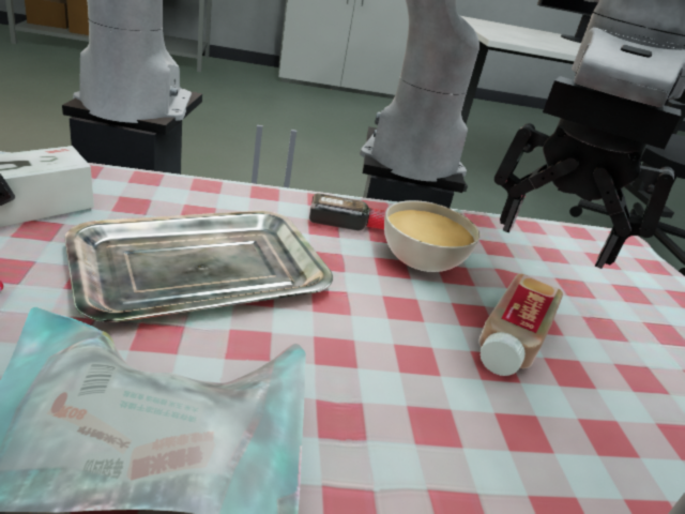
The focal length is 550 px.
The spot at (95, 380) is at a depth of 38.2cm.
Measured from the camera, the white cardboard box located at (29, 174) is 59.5cm away.
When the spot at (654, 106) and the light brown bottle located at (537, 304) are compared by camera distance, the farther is the light brown bottle located at (537, 304).
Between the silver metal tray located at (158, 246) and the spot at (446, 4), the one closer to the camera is the silver metal tray located at (158, 246).
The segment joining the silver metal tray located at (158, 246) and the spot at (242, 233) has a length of 10.2cm.
